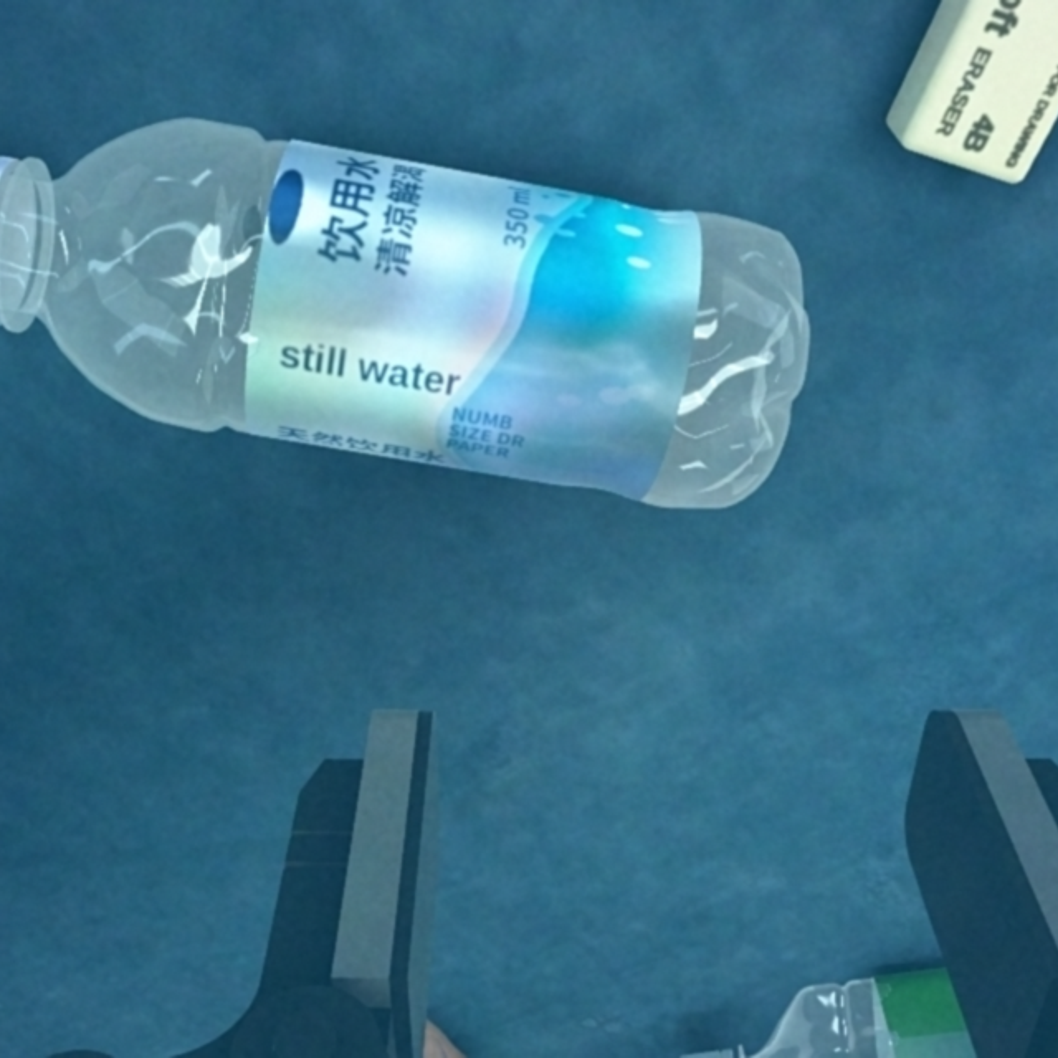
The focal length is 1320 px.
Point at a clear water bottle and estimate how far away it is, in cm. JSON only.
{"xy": [620, 341], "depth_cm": 23.1}
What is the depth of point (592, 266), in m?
0.23
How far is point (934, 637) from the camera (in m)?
0.34
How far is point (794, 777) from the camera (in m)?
0.36
